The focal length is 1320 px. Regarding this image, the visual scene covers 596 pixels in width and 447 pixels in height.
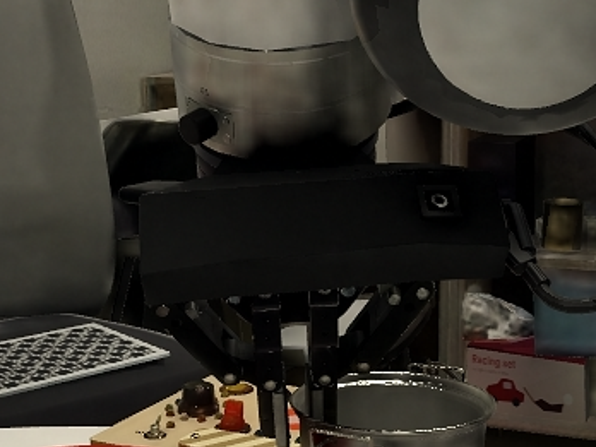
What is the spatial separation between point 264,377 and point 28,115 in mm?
1530

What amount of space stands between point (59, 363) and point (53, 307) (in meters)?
0.329

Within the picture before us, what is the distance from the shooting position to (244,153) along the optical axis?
0.505 m

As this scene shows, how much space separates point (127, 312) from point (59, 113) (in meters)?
0.471

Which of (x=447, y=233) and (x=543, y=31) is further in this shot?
(x=447, y=233)

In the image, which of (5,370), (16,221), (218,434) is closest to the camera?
(218,434)

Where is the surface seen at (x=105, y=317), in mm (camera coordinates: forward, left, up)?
(2234, 325, -159)

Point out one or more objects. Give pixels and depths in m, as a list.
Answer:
- silver pot (418, 425): 0.678 m
- patterned panel (0, 370): 1.792 m

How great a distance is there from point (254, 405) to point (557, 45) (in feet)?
1.718

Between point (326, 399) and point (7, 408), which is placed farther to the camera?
point (7, 408)

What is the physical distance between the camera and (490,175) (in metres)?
0.481

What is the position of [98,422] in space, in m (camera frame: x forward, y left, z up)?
(1.681, 0.253, -0.253)

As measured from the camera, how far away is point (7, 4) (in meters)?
2.065

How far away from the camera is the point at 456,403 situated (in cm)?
66.3

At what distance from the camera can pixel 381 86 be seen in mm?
511

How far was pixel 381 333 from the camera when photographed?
1.945ft

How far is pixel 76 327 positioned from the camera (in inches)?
78.11

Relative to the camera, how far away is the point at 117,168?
7.771 ft
